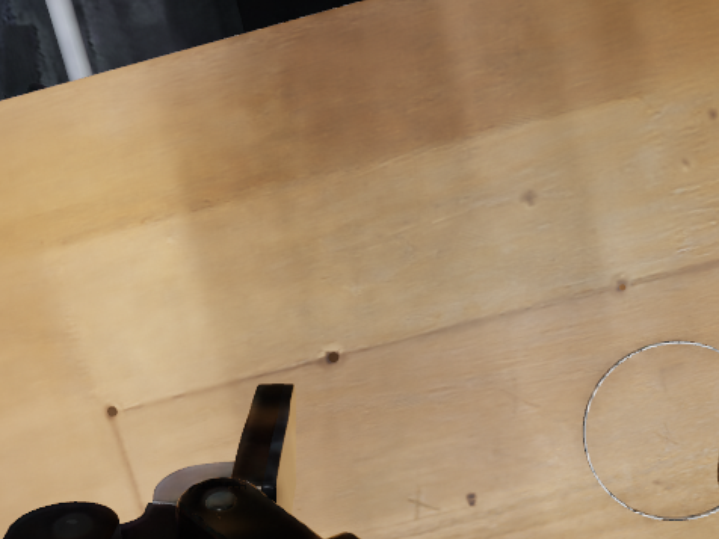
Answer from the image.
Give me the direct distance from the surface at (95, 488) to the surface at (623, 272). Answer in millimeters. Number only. 251
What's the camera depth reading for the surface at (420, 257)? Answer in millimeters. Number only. 343
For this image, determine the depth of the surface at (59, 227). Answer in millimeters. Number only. 353
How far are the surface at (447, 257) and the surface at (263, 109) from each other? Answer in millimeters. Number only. 100
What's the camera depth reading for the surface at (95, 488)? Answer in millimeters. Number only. 364
